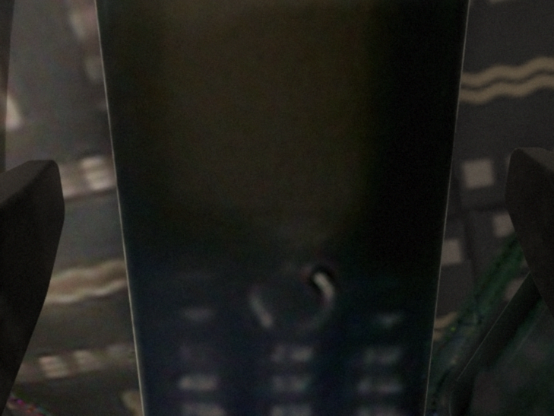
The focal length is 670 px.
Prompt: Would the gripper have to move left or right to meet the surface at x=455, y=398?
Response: Right

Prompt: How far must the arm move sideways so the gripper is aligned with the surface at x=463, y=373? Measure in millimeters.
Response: 38 mm right

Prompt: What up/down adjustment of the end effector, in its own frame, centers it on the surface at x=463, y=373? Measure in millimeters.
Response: 54 mm down

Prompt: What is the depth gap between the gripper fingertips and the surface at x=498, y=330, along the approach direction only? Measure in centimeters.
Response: 0.9 cm

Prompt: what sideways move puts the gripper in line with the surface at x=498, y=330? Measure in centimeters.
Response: 4.3 cm right

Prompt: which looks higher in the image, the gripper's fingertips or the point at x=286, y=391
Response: The gripper's fingertips

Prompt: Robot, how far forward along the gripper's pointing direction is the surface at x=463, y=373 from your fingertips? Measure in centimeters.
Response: 1.1 cm

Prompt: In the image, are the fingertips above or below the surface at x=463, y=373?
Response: Above

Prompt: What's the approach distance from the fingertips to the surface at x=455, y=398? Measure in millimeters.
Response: 8 mm

